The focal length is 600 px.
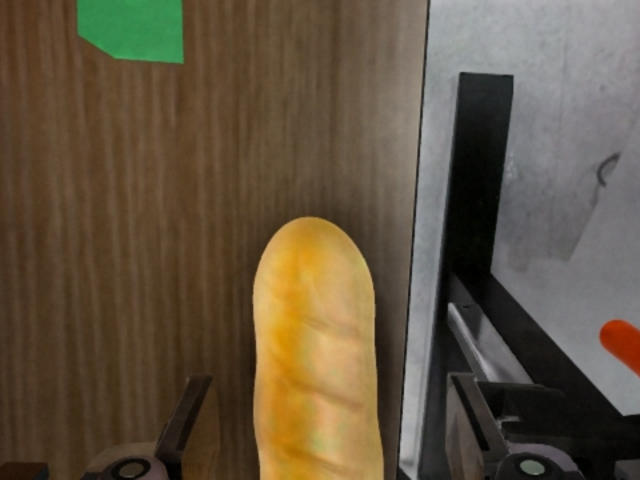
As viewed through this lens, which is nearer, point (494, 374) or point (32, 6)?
point (32, 6)

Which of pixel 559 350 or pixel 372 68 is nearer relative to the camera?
pixel 372 68

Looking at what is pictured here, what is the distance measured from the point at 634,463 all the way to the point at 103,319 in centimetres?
12.7

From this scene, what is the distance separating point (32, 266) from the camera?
6.20 inches

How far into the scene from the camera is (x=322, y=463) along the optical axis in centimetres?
14.1

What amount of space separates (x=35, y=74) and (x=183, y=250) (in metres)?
0.055

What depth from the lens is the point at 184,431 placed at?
0.408 feet

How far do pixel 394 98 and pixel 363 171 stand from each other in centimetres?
1.9

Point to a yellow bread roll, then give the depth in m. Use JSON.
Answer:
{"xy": [302, 358], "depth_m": 0.134}

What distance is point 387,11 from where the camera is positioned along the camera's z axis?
14.1 centimetres

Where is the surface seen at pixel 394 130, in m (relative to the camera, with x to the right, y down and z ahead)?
(0.018, -0.027, 0.148)

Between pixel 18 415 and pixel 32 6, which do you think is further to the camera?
pixel 18 415

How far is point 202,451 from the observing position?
0.134m

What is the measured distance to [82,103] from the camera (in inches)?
5.81

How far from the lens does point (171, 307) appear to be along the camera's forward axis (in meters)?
0.159

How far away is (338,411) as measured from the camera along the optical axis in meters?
0.139

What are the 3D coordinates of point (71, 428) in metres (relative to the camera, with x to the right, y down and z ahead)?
(-0.069, 0.052, 0.168)

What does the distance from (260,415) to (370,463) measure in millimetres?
29
